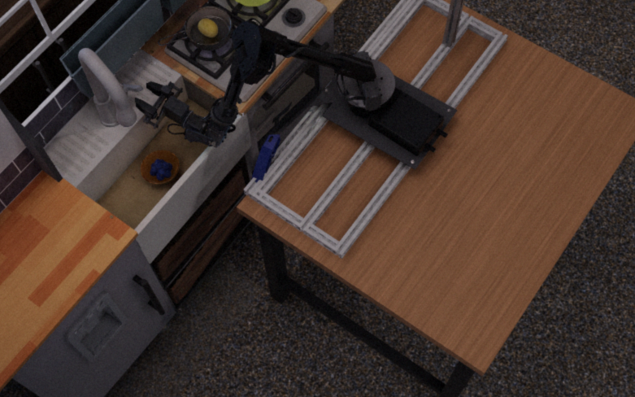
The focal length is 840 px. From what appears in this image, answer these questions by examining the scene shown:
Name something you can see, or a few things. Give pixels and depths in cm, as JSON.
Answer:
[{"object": "tap spout", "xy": [106, 80], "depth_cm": 146.2}, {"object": "orange container", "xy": [147, 166], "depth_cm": 175.5}, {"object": "metal pot", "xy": [202, 40], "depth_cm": 175.1}]

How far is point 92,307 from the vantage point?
1612 millimetres

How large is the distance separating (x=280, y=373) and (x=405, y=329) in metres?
0.321

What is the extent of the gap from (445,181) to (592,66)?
0.962 metres

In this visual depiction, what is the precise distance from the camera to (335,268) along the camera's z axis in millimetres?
1568

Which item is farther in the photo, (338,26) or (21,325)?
(338,26)

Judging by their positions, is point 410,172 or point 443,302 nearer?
point 443,302

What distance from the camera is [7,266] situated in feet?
5.172

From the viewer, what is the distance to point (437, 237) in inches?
62.68

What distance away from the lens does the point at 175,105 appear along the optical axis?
5.328 ft

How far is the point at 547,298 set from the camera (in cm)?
209.0

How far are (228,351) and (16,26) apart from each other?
2.935 feet

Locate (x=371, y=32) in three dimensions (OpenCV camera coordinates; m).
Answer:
(0.154, -0.476, 2.435)

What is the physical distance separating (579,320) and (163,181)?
1.065 m

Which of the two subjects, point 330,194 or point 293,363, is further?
point 293,363

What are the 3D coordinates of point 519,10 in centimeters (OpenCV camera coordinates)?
(58.5, -54.3, 246.0)

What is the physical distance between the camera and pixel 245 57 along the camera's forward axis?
1432 millimetres

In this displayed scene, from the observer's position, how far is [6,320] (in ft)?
5.026
